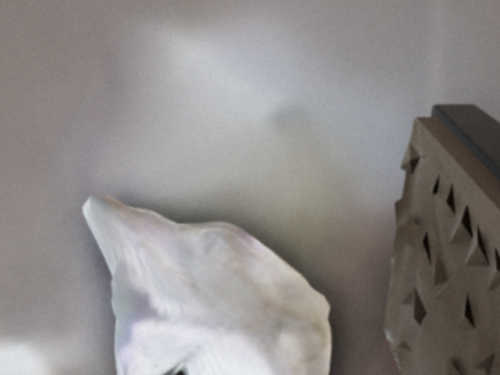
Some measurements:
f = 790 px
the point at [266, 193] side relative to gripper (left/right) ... right
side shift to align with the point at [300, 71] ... 0.02 m right
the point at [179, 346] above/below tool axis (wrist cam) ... 0.03 m down
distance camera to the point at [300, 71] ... 0.13 m
